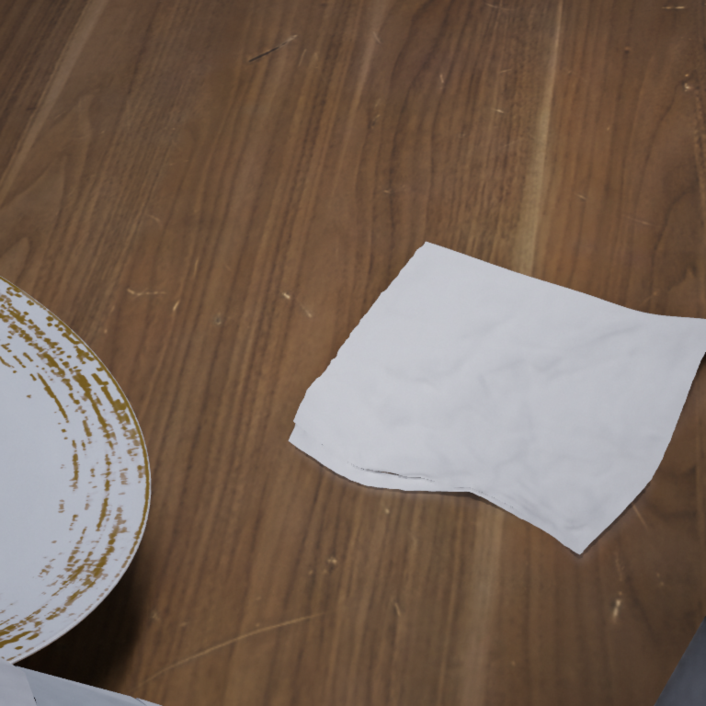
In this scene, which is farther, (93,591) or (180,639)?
(180,639)

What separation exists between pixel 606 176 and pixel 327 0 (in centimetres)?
24.3

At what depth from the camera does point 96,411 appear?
0.598m

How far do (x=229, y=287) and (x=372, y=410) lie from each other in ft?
0.386

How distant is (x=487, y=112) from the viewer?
85.4 cm

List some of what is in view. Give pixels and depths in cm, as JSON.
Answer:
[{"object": "white cloth", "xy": [576, 450], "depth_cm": 65.5}]

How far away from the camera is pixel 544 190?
799 millimetres

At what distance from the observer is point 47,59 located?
3.024 ft

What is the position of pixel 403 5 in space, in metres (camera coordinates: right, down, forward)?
(0.030, -0.211, 0.943)

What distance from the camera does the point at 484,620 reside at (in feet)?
1.967

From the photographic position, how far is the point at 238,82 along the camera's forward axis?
2.923ft

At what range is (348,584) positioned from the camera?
2.023 feet

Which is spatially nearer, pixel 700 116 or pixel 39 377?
pixel 39 377

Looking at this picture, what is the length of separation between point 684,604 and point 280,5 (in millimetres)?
500

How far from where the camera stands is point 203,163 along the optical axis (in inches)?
32.84

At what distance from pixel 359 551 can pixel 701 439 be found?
156 millimetres

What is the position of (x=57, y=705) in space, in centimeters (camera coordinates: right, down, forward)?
(-3.4, 4.1, 18.0)

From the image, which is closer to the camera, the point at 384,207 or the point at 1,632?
the point at 1,632
